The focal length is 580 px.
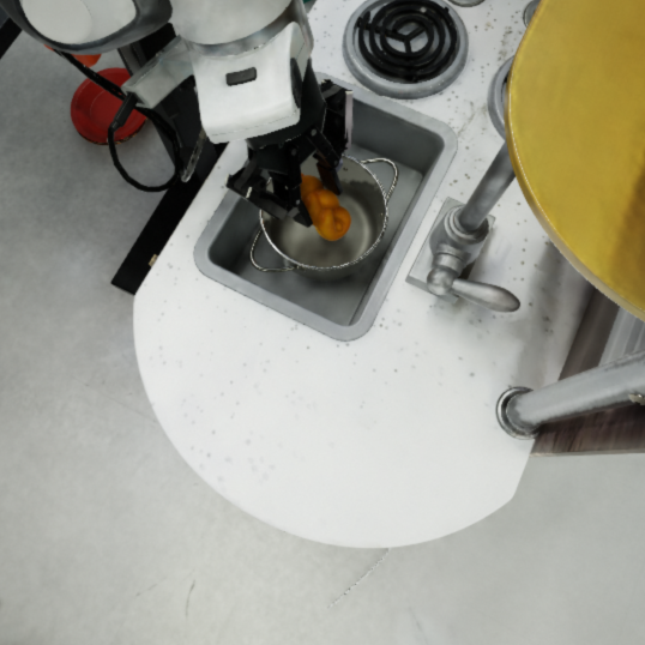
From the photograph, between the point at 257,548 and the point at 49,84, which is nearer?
the point at 257,548

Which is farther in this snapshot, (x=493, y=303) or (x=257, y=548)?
(x=257, y=548)

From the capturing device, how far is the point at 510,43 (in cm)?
61.1

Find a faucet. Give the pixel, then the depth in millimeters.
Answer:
(480, 198), 427 millimeters

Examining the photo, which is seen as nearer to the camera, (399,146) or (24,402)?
(399,146)

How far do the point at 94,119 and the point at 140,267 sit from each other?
1.216 ft

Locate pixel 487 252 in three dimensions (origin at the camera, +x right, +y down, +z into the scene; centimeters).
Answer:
(15.7, -6.8, 55.4)

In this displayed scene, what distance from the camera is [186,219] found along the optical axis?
56.2 cm

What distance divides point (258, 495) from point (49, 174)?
98.7 centimetres

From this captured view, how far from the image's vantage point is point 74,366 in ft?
3.608

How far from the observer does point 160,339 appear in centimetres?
53.3

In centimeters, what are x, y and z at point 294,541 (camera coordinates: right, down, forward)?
(-5.0, 37.8, 102.8)

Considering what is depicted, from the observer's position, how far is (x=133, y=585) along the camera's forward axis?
39.78 inches

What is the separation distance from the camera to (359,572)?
101.7 centimetres

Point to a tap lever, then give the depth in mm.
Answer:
[495,299], 480 mm

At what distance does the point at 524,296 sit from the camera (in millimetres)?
543

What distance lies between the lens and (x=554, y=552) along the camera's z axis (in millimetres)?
1025

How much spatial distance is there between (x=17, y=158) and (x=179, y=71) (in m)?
0.949

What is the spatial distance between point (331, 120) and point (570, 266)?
26.3 cm
